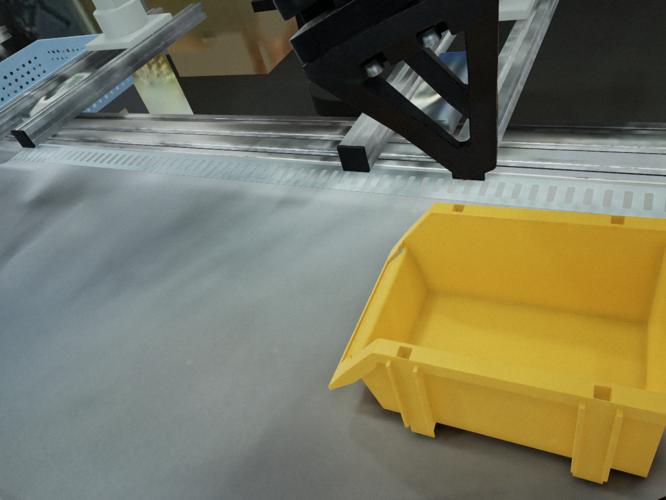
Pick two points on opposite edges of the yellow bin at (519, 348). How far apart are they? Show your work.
Real size ~ 13.4 cm
Edge pixels: (494, 437), (511, 207)
Size in the image = sqrt((511 - 494)**2 + (437 - 207)**2) = 231 px
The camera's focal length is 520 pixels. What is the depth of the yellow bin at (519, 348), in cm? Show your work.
Depth = focal length * real size / size in the image = 520 * 13.4 / 231 = 30.2 cm
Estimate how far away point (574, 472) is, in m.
0.26
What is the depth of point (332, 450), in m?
0.32
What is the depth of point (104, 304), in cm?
47.5
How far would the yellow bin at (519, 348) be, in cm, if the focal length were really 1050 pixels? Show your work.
Depth = focal length * real size / size in the image = 1050 * 13.4 / 231 = 60.9 cm
